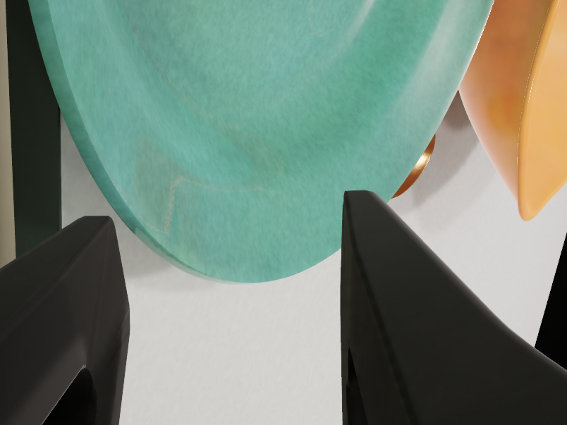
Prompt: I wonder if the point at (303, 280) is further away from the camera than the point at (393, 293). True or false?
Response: true

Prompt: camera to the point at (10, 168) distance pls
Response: 121 centimeters

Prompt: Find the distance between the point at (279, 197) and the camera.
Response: 25 centimeters

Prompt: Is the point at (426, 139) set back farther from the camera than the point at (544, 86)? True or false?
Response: false

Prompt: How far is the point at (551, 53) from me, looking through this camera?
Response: 48 centimeters

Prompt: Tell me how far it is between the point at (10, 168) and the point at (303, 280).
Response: 95 centimeters

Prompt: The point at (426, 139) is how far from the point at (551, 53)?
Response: 21 centimeters

